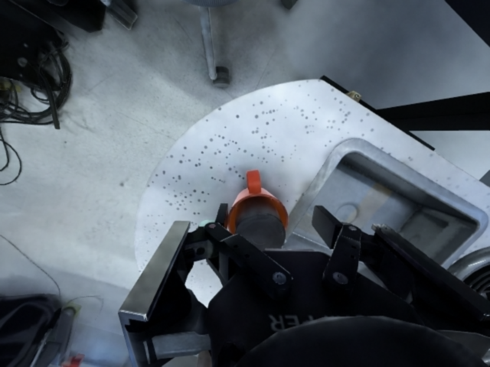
**If I wanted my jaws lined up with pixel 473,256, how far would I slide sideways, in centimeters? Positive means right.**
29.3

**Find the gripper displacement, left-right and up-down in the camera view, that aligns it with pixel 354,95. Report lengths in centimeters. Positive means right and down.**
(9.1, -10.8)

**How much more forward travel do the fingers need to be level with pixel 473,256, in centimeters?**
2.7

**Left or right of the gripper: pixel 370,218?**
right

**How far does the hand need to go straight ahead to be even with pixel 354,95, in centimeters?**
4.0

**tcp to pixel 370,218 along the approach axis, how far
Report lengths in centimeters.**
9.6

